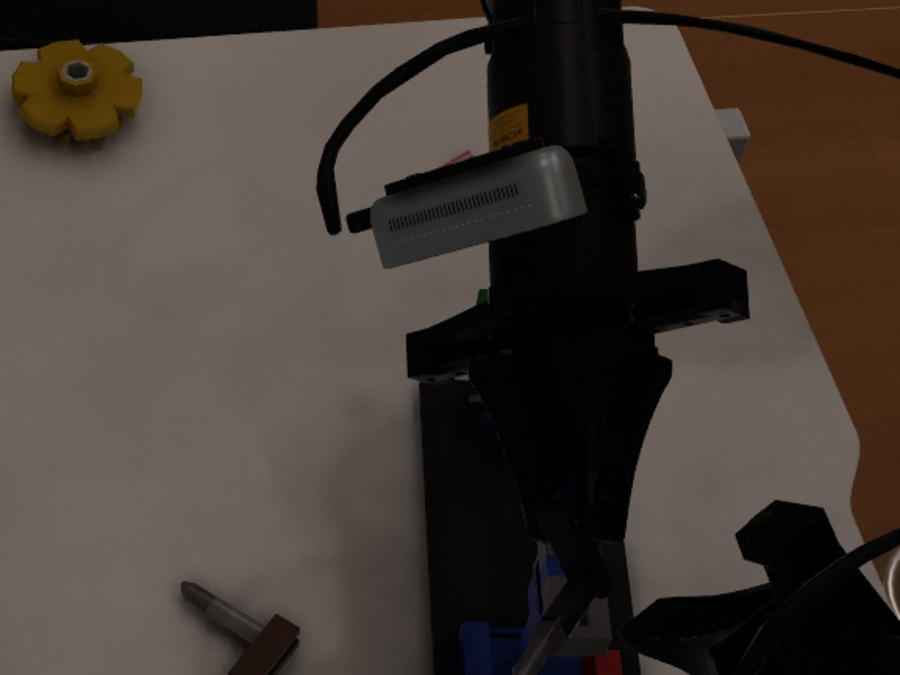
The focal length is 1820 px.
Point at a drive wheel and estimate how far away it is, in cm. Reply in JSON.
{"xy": [69, 75], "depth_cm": 121.9}
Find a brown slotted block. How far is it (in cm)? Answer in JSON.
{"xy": [267, 653], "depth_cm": 97.5}
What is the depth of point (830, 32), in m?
2.45
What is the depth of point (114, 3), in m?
1.74
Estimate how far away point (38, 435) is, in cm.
107.3
